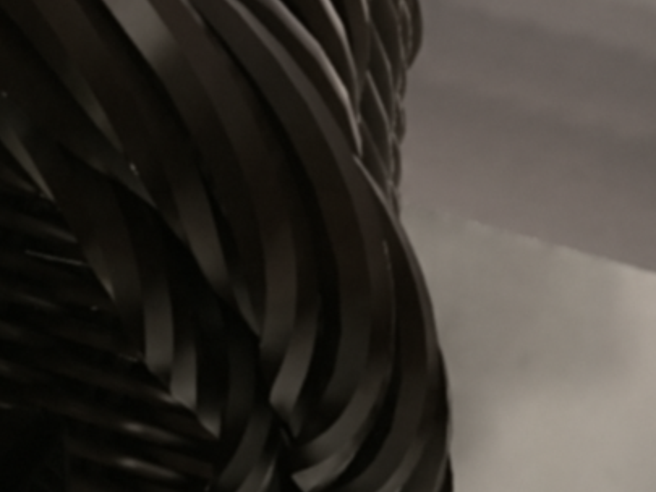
measured depth of pixel 38,180	6.5 cm
pixel 26,293 z-depth	22.9 cm
depth order pixel 238,57 vs pixel 507,180 - farther	Pixel 507,180
distance between pixel 507,180 and pixel 634,123	14.6 cm
distance from camera to pixel 507,211	62.4 cm
pixel 549,131 depth	45.3 cm
